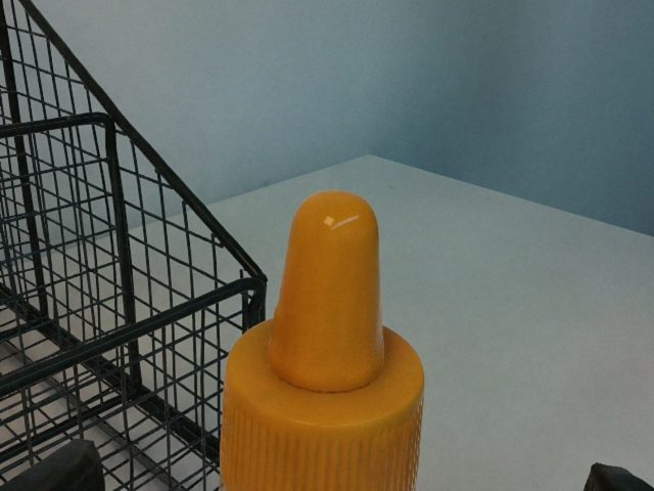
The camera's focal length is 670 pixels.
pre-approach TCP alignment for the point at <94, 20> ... 166 mm to the left; 103 mm up
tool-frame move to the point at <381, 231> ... 28 mm to the right; 54 mm down; 422 mm forward
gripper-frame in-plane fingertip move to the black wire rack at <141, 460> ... 87 mm to the left; 90 mm down
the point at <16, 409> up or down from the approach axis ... down
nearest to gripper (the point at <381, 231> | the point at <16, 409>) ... the point at <16, 409>
